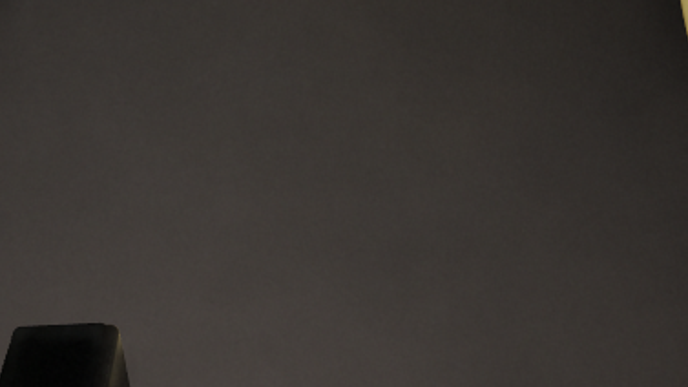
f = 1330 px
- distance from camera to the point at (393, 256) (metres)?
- 0.237 m
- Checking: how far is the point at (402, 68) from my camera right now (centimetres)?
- 23.0 cm
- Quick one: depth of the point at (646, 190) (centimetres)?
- 23.5 cm
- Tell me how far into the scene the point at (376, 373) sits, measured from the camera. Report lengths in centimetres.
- 24.1 cm
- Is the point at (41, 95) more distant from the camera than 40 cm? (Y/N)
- N
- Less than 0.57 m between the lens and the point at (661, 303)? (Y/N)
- Y
